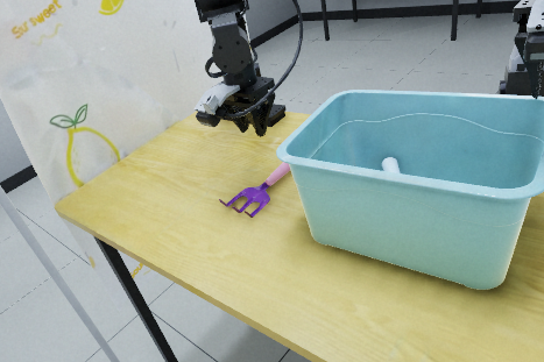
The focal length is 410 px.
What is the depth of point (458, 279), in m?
0.541
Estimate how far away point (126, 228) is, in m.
0.853
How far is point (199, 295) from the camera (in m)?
0.673
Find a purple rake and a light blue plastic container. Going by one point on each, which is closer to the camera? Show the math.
Purple rake: pixel (284, 169), depth ~ 85.5 cm
Light blue plastic container: pixel (466, 185), depth ~ 44.4 cm
Depths: 44.4 < 85.5
Closer to the camera: light blue plastic container
